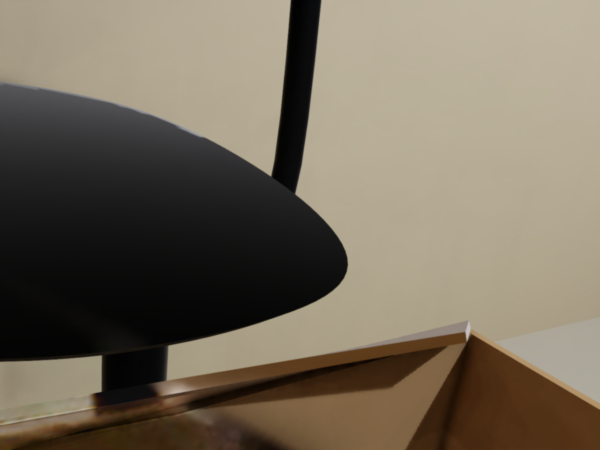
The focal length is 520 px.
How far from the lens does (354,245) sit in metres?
1.060

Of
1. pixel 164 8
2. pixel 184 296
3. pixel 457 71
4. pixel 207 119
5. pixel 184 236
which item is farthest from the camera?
pixel 457 71

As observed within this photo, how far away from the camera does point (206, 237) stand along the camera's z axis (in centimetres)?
21.5

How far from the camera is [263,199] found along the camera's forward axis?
0.922ft

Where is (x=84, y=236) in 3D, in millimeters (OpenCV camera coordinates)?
(-83, 4, 200)

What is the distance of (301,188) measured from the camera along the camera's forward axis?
95.0 centimetres

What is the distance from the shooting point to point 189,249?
20.1cm

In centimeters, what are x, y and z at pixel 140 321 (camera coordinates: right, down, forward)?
(-4.5, 2.7, 14.5)

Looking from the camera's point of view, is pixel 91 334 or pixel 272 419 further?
pixel 272 419

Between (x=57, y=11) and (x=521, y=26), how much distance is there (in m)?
0.893

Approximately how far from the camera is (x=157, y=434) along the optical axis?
16.1cm

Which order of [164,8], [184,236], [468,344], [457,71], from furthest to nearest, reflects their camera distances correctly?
[457,71], [164,8], [468,344], [184,236]

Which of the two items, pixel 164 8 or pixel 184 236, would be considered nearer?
pixel 184 236

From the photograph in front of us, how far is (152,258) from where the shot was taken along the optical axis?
0.615ft

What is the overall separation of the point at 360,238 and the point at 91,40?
23.96 inches

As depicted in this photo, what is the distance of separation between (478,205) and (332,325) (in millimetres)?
446

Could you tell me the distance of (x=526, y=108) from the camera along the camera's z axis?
1.178 metres

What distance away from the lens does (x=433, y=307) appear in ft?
4.106

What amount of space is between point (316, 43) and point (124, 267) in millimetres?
250

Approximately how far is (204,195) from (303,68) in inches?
5.68

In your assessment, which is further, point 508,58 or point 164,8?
point 508,58

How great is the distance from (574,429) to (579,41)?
1.238 m

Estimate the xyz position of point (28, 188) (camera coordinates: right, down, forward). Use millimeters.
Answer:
(-130, -18, 249)
